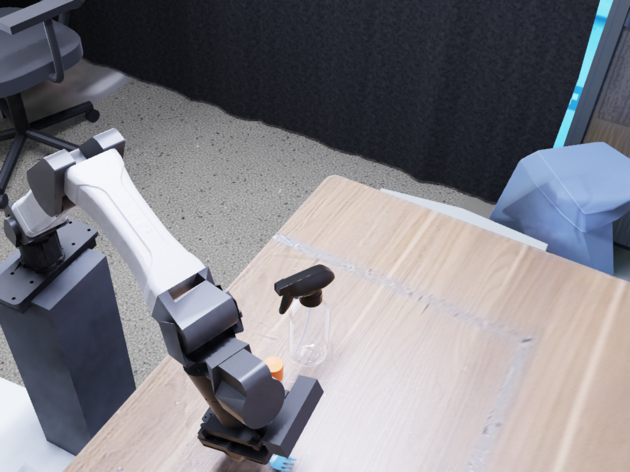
depth of the black sprayer seen at (306, 292) (millimetres)	967
lens-to-point at (47, 422) distance (millimetres)	1451
the point at (307, 252) camera range (millimetres)	1257
Euclidean the black sprayer seen at (306, 292)–the clear spray bottle seen at (306, 353) (millimetres)	122
estimated depth of the clear spray bottle seen at (306, 353) (millimetres)	1044
distance from camera to the point at (4, 298) (millimetres)	1132
the point at (286, 278) camera depth (millimetres)	957
